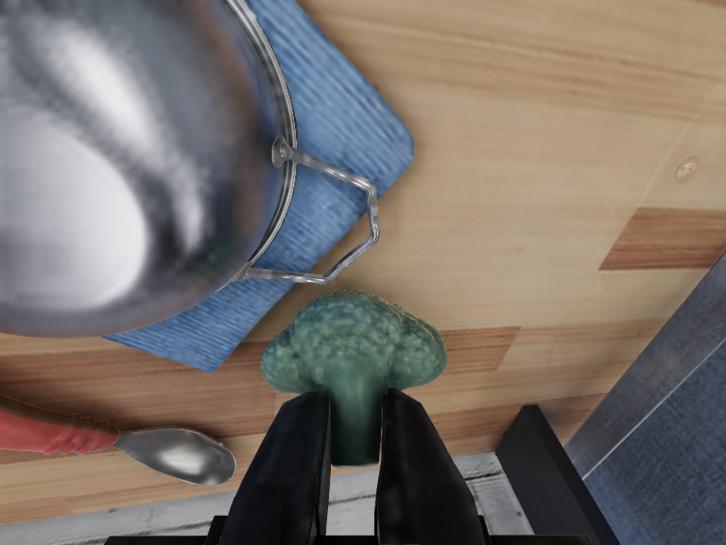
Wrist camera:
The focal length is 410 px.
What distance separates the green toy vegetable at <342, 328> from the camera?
About 111 millimeters
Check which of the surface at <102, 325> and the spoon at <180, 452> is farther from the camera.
The spoon at <180, 452>
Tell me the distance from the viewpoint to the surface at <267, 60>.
About 86 millimeters
